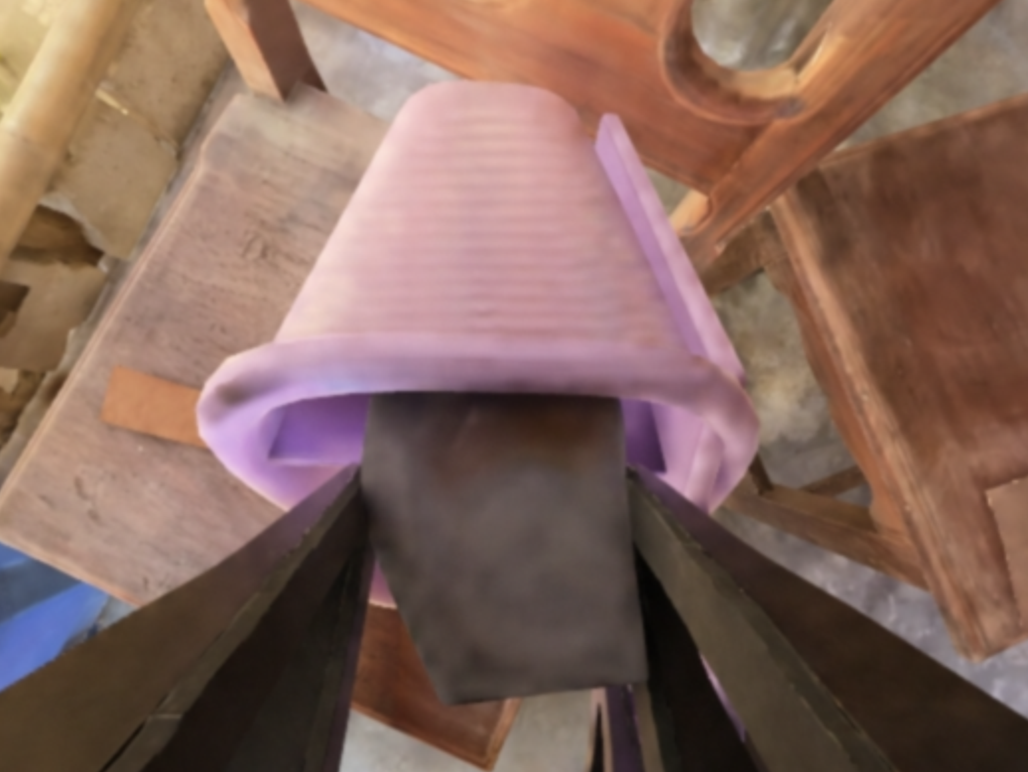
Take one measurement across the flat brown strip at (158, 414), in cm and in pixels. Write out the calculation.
Physical size ≈ 4.2 cm
Edge pixels: (153, 434), (168, 381)
Apparent size = sqrt((168 - 153)^2 + (434 - 381)^2) = 55 px
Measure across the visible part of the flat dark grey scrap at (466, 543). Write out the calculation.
Physical size ≈ 4.3 cm
Edge pixels: (375, 552), (630, 527)
Apparent size = sqrt((630 - 375)^2 + (552 - 527)^2) = 256 px
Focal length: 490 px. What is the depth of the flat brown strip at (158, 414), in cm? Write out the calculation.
Distance from the camera = focal length * physical size / apparent size = 490 * 4.2 / 55 = 37.4 cm
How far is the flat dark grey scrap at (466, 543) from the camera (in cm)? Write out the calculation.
Distance from the camera = focal length * physical size / apparent size = 490 * 4.3 / 256 = 8.2 cm
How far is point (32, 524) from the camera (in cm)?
37.0
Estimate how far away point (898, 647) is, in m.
0.046
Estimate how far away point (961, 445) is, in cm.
40.0
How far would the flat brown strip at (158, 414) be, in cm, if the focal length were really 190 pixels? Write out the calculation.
Distance from the camera = focal length * physical size / apparent size = 190 * 4.2 / 55 = 14.5 cm
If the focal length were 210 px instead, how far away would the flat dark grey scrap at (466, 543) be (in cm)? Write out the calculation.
Distance from the camera = focal length * physical size / apparent size = 210 * 4.3 / 256 = 3.5 cm
